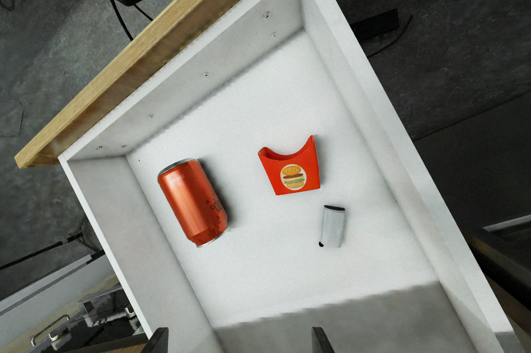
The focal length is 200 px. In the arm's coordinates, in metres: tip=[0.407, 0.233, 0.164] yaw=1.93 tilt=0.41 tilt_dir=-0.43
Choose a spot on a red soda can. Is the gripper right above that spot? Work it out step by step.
Red soda can: at (186, 173)
Where the gripper would land: (282, 219)
Gap right in the picture ≈ -0.125 m
Gap up in the picture ≈ 0.073 m
Picture right, in the arm's axes = (cos(yaw), sin(yaw)) = (cos(1.93), sin(1.93)) = (-0.352, 0.936)
Picture up, in the arm's axes = (-sin(yaw), cos(yaw)) = (-0.936, -0.352)
Move = gap right × picture right + gap up × picture up = -0.125 × (-0.352, 0.936) + 0.073 × (-0.936, -0.352) = (-0.024, -0.143) m
Goal = tip + move = (0.407, 0.233) + (-0.024, -0.143) = (0.383, 0.090) m
Distance to move = √((-0.024)² + (-0.143)²) = 0.145 m
Lined up (within 0.02 m)? 0.145 ≥ 0.02, so no
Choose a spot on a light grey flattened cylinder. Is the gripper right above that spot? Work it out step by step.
Light grey flattened cylinder: at (333, 222)
Where the gripper would land: (282, 219)
Gap right in the picture ≈ 0.070 m
Gap up in the picture ≈ 0.011 m
Picture right, in the arm's axes = (cos(yaw), sin(yaw)) = (cos(1.93), sin(1.93)) = (-0.352, 0.936)
Picture up, in the arm's axes = (-sin(yaw), cos(yaw)) = (-0.936, -0.352)
Move = gap right × picture right + gap up × picture up = 0.070 × (-0.352, 0.936) + 0.011 × (-0.936, -0.352) = (-0.035, 0.062) m
Goal = tip + move = (0.407, 0.233) + (-0.035, 0.062) = (0.372, 0.295) m
Distance to move = √((-0.035)² + 0.062²) = 0.071 m
Lined up (within 0.02 m)? 0.071 ≥ 0.02, so no
